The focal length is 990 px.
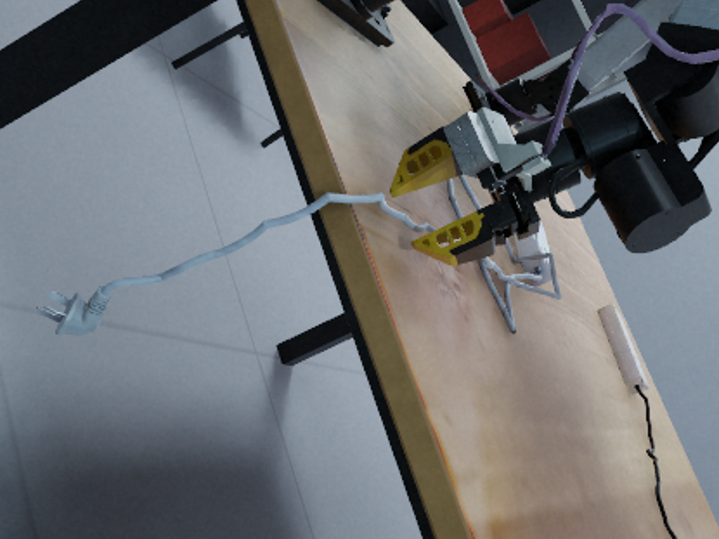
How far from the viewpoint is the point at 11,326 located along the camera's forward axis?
1.528 meters

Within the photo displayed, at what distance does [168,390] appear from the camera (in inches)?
72.32

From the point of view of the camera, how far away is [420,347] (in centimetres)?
73.1

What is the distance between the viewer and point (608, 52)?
1.473 meters

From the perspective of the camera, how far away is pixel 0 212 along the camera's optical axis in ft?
5.329

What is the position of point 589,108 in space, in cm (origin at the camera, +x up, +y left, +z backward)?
(12.7, -18.2, -77.3)

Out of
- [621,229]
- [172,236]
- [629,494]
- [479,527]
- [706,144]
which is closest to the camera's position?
[479,527]

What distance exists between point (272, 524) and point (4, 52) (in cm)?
119.8

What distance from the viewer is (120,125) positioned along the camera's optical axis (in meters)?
2.110

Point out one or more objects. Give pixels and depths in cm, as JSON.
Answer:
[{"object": "white cord", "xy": [71, 319], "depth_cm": 77.9}, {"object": "white power strip", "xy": [626, 352], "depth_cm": 167.2}]

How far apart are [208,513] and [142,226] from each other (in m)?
0.591

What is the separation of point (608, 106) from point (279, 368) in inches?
63.23

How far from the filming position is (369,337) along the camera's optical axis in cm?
70.6

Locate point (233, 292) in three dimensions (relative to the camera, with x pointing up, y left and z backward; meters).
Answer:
(-0.050, 0.282, -2.243)

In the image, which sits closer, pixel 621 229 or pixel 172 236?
pixel 621 229

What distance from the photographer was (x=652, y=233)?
736mm

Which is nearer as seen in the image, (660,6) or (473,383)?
(473,383)

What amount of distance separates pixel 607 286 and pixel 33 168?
3.811 ft
